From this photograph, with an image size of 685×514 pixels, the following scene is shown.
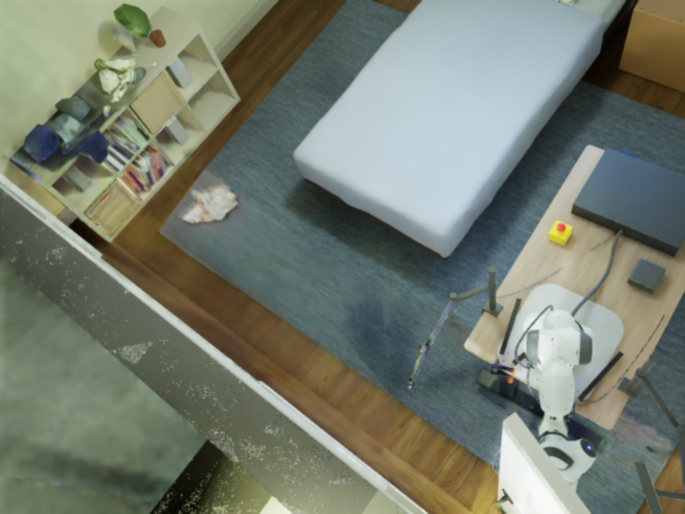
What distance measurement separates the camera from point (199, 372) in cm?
114.2

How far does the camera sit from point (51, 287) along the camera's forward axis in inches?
51.16

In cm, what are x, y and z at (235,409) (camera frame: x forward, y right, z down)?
(109.7, -18.9, 26.9)

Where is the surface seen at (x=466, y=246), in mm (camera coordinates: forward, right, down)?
(3806, 759, -63)

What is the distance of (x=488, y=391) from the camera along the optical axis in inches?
133.96

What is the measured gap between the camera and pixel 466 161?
3.441 metres

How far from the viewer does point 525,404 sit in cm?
325.4

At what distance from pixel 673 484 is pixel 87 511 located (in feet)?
8.754

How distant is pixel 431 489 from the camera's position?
3253 millimetres

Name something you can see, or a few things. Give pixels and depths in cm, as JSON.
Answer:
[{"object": "emergency stop box", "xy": [557, 232], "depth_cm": 284.7}, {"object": "control box", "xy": [615, 178], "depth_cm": 286.7}, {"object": "small dark grey box", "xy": [643, 272], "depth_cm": 268.8}]

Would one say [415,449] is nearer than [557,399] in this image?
No

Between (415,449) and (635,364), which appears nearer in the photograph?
(635,364)

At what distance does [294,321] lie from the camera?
383.4cm

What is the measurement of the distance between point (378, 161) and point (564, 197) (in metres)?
1.063

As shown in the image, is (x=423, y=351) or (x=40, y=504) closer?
(x=40, y=504)

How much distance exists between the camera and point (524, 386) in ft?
11.064

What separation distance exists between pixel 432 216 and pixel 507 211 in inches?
29.62

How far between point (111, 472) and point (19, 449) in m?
0.576
